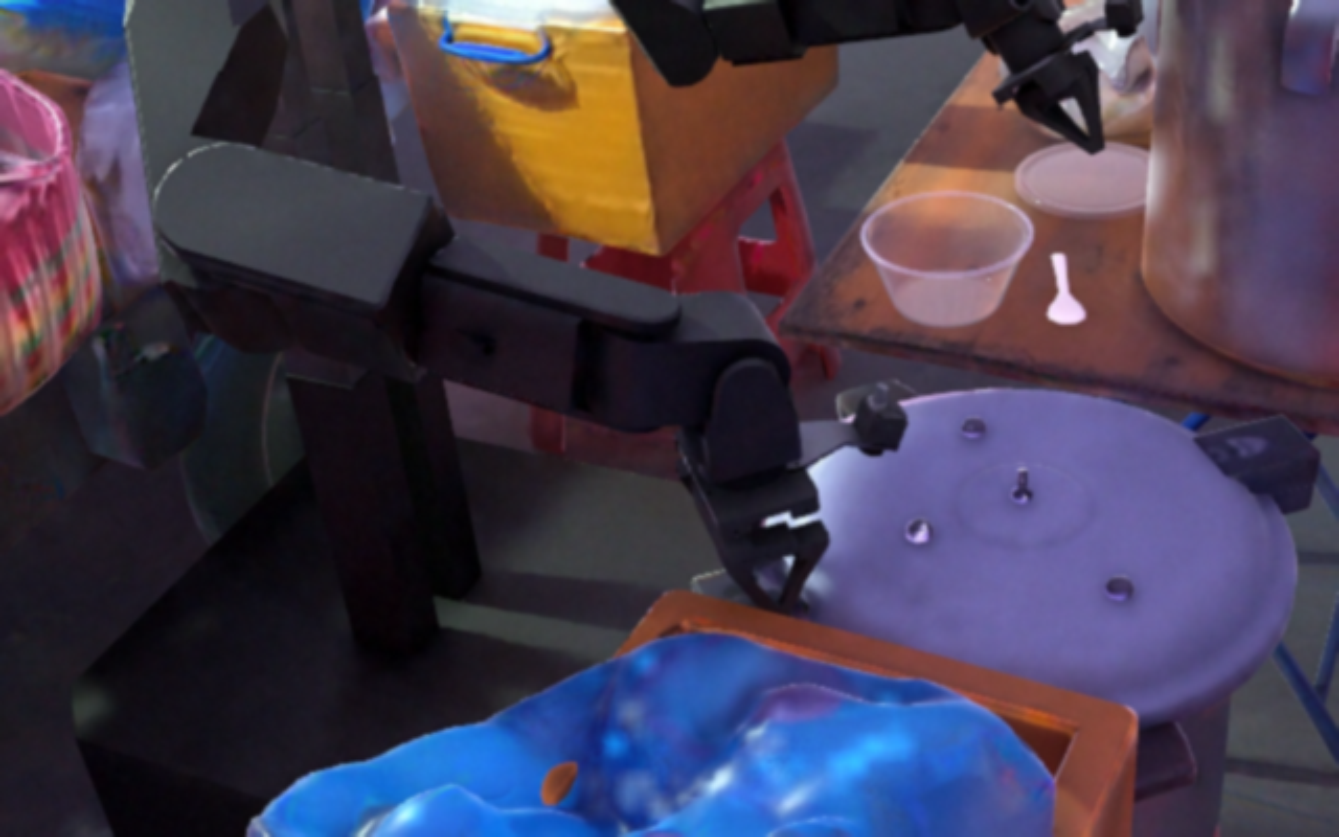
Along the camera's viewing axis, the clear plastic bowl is 1.5 meters out.
